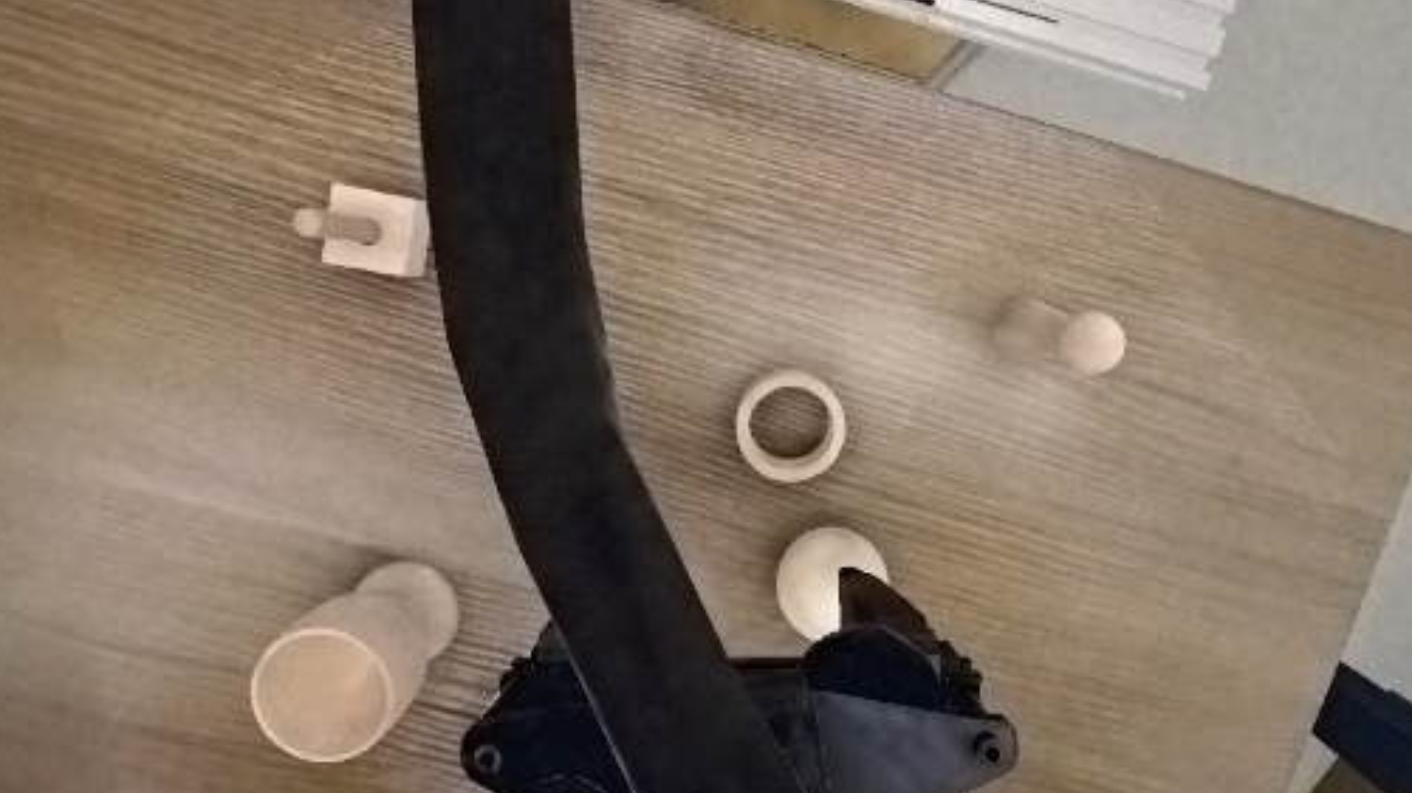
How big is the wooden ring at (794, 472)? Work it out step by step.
Actual span ≈ 4.2 cm
Edge pixels: (790, 370), (790, 482)
Span in pixels = 482 - 370 = 112 px
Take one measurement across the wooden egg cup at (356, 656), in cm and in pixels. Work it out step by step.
Actual span ≈ 4.4 cm
Edge pixels: (311, 611), (406, 706)
Span in pixels = √((406 - 311)² + (706 - 611)²) = 134 px
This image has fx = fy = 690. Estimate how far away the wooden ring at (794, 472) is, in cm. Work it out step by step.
Distance from the camera = focal length · actual span / span in pixels = 690 · 4.2 / 112 = 25.9 cm
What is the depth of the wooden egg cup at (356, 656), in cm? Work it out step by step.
Distance from the camera = focal length · actual span / span in pixels = 690 · 4.4 / 134 = 22.7 cm
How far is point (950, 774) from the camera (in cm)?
12.5
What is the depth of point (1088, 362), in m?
0.21
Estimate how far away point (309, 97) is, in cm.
25.8
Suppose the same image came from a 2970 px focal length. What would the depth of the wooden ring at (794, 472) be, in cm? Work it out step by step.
Distance from the camera = focal length · actual span / span in pixels = 2970 · 4.2 / 112 = 111.4 cm
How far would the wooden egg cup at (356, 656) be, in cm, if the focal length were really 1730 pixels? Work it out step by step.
Distance from the camera = focal length · actual span / span in pixels = 1730 · 4.4 / 134 = 56.8 cm
